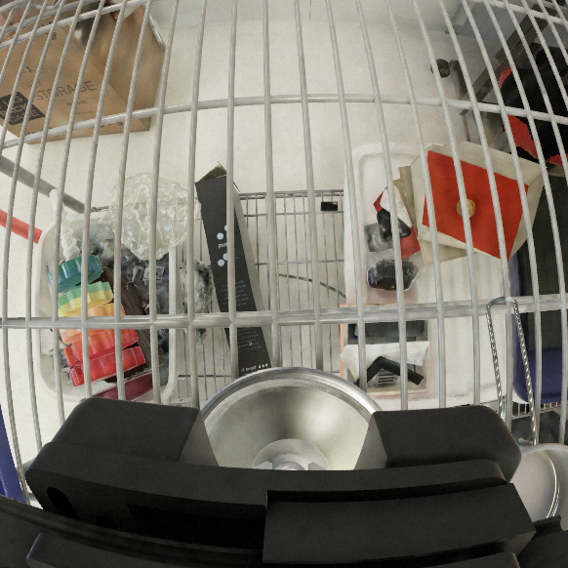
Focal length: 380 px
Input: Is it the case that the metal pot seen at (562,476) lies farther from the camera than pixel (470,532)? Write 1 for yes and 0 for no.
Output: 1
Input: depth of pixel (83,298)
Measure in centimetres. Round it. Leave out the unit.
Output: 18
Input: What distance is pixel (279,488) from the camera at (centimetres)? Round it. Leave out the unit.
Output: 4
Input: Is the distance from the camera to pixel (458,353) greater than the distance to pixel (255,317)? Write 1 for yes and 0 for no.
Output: 1
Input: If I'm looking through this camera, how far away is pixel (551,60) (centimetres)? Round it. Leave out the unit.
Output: 19
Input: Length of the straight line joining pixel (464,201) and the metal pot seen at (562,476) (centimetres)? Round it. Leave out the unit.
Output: 17
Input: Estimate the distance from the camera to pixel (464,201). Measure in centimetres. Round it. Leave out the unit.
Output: 18
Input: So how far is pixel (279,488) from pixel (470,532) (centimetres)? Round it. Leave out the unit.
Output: 2
